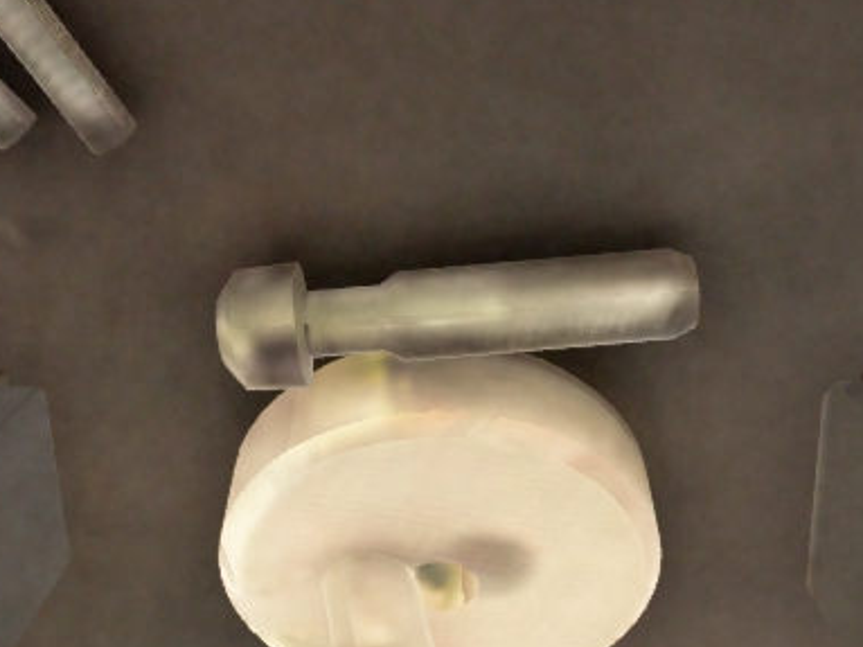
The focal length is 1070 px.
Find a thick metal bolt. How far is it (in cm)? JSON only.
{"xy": [280, 346], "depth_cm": 8.4}
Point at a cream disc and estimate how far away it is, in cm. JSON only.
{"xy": [406, 571], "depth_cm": 9.6}
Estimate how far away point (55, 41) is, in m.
0.074
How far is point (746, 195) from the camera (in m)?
0.087
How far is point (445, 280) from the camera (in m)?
0.086
